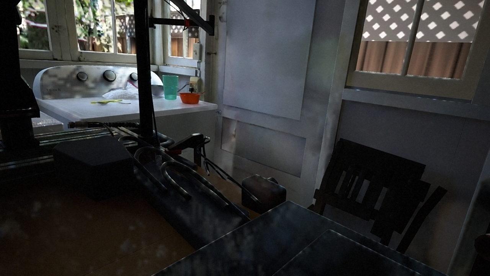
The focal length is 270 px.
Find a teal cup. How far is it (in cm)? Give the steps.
Location: (172, 88)
Edges: (170, 75), (170, 100)
Size in the image = 100 - 75 = 25 px
Actual size: about 14.3 cm
Depth = focal length * actual size / size in the image = 270 * 14.3 / 25 = 154.4 cm
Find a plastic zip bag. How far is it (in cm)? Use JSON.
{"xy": [125, 93], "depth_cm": 148.5}
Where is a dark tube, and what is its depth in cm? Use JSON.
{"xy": [210, 193], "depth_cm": 45.0}
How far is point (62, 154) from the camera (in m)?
0.514
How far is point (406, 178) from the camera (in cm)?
110.3
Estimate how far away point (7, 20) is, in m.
0.509
